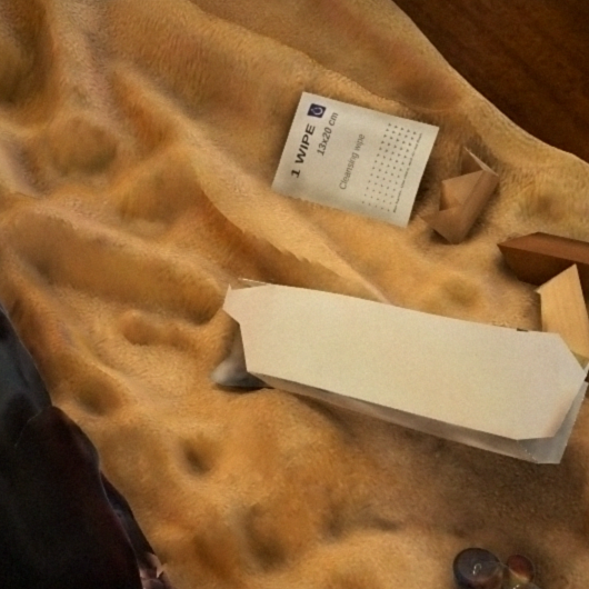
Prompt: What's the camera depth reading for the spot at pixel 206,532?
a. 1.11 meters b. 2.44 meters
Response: a. 1.11 meters

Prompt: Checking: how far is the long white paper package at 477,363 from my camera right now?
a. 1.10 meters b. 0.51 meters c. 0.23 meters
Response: a. 1.10 meters

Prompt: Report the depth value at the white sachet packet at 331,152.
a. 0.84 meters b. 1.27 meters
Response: b. 1.27 meters

